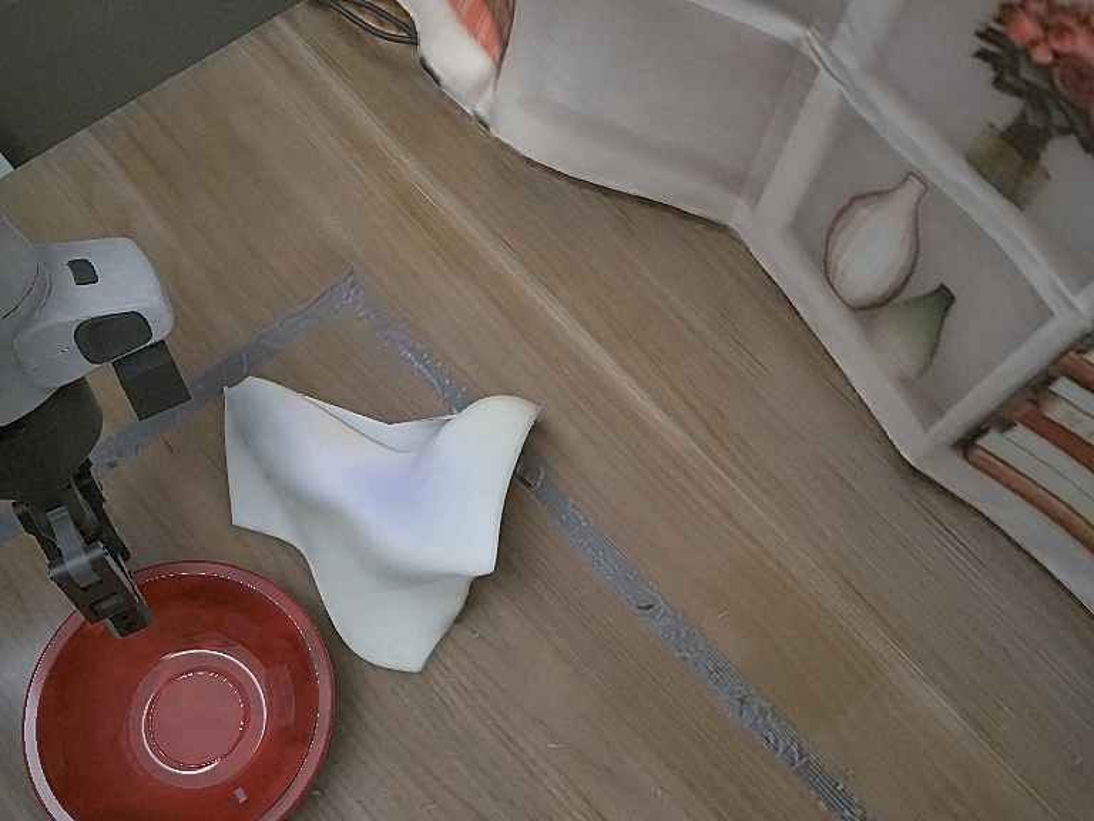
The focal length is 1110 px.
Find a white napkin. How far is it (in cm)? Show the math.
Pixel: (299, 472)
Endpoints: (365, 659), (382, 422)
Apparent size = √((382 − 365)² + (659 − 422)²) = 238 px
Actual size ≈ 14.6 cm
Distance = focal length × actual size / apparent size = 1110 × 14.6 / 238 = 68.1 cm
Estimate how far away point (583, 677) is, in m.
0.687
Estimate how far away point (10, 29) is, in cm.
184.4
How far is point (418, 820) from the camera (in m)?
0.646
